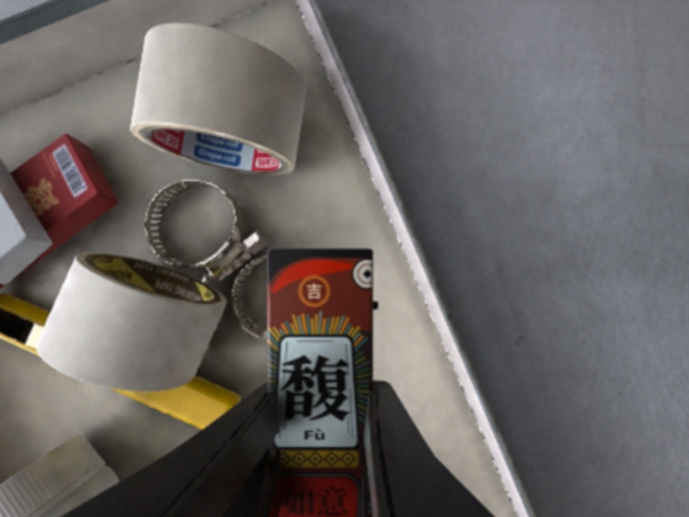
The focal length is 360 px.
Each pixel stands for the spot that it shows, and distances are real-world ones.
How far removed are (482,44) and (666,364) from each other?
0.545 ft

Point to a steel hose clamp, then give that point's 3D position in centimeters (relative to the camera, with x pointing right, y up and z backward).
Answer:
(218, 269), at (-5.0, -0.4, -15.0)

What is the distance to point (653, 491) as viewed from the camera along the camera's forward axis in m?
0.155

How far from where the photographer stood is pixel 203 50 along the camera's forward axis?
107mm

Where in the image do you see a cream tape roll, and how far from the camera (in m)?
(245, 91), 0.110 m

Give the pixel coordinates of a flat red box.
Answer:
(69, 190)

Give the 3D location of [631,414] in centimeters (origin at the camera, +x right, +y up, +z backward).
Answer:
(12.9, -7.0, -15.6)

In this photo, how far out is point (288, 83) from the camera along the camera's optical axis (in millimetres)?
120

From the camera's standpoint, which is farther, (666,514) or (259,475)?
(666,514)

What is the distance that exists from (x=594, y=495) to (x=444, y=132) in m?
0.177

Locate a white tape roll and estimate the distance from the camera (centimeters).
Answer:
(127,307), 11.2 centimeters

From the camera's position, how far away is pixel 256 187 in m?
0.159

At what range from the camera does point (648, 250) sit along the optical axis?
0.155 meters

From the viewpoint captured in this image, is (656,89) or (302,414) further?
(656,89)

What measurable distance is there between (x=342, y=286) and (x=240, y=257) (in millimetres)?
81

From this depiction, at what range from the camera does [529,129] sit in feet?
0.521

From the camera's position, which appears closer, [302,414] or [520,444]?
[302,414]

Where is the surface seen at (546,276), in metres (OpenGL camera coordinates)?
(0.091, -0.008, -0.158)

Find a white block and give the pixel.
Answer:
(3, 232)

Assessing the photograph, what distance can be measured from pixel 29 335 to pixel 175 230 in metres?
0.068

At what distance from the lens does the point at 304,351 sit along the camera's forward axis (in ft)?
0.267

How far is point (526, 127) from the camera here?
0.159 m
